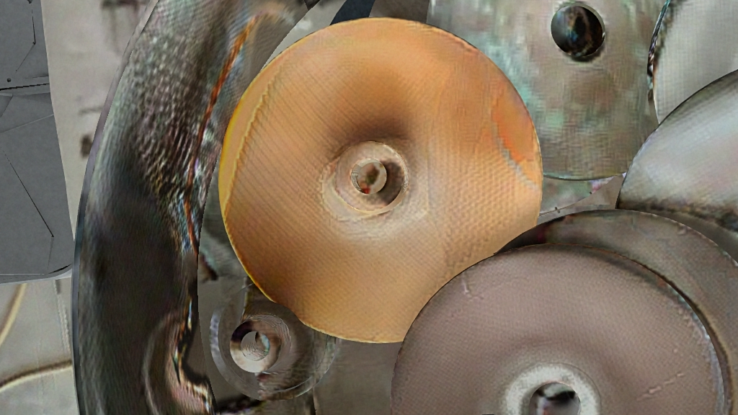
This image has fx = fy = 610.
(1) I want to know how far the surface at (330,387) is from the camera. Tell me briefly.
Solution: Roughly 8.5 in from the viewpoint.
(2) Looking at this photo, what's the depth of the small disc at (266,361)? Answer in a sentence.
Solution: The small disc at (266,361) sits about 7.3 in away.
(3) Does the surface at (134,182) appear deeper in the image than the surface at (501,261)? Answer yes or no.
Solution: no
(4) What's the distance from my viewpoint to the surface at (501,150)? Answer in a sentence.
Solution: It's 7.7 in away.
